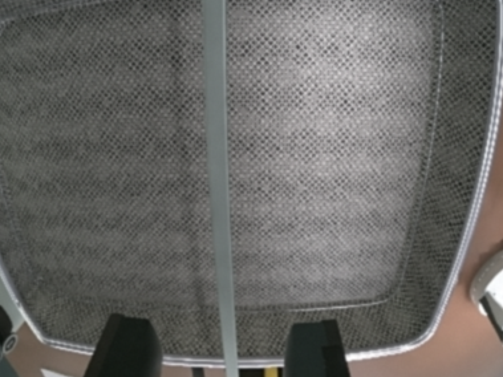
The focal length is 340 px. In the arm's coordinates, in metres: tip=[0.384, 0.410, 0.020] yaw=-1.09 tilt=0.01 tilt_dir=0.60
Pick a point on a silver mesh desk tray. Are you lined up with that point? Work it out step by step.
Silver mesh desk tray: pixel (138, 114)
Where the gripper would land: (224, 321)
Gap right in the picture ≈ -0.063 m
Gap up in the picture ≈ 0.042 m
Picture right, in the arm's axes = (cos(yaw), sin(yaw)) = (cos(-1.09), sin(-1.09)) = (0.462, -0.887)
Picture up, in the arm's axes = (-sin(yaw), cos(yaw)) = (0.887, 0.462)
Move = gap right × picture right + gap up × picture up = -0.063 × (0.462, -0.887) + 0.042 × (0.887, 0.462) = (0.008, 0.075) m
New position = tip + move = (0.384, 0.410) + (0.008, 0.075) = (0.392, 0.485) m
Length of the move = √(0.008² + 0.075²) = 0.075 m
Lined up (within 0.02 m)? 0.075 ≥ 0.02, so no
